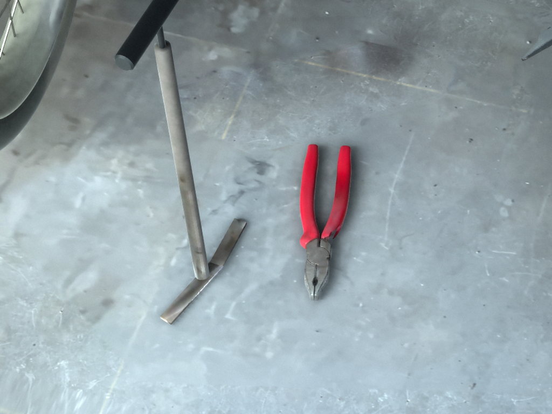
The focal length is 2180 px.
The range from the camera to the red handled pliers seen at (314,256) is 2.7 metres.
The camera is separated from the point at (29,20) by 2.8 metres.
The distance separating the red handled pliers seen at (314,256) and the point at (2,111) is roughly 0.4 metres.
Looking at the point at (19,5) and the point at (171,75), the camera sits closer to the point at (171,75).
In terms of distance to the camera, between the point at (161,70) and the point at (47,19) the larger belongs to the point at (47,19).
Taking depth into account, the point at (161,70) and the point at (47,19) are 0.5 metres apart.
